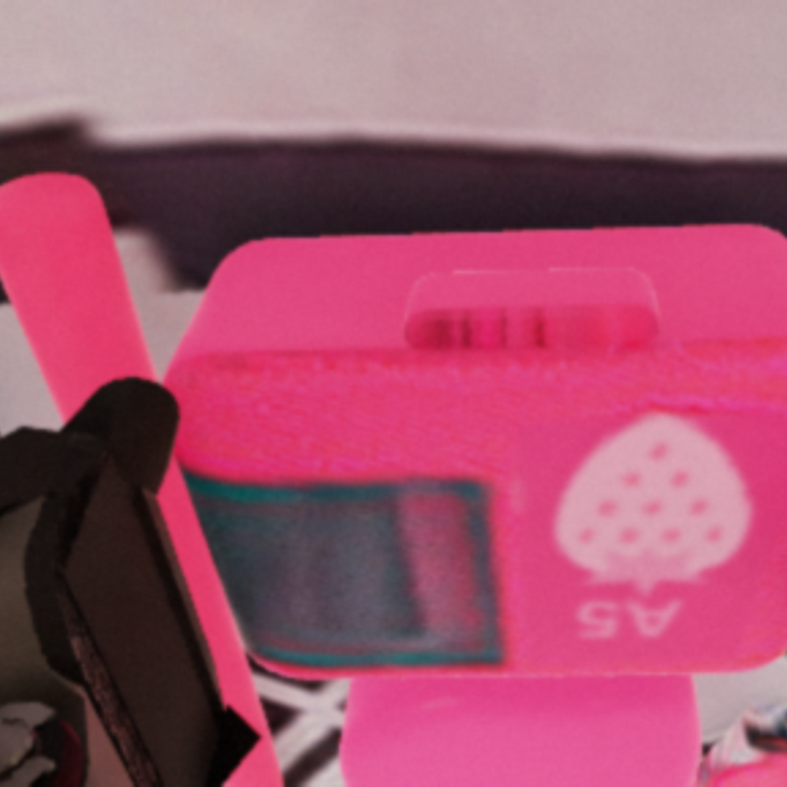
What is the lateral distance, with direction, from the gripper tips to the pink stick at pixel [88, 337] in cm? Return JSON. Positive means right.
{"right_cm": -6}
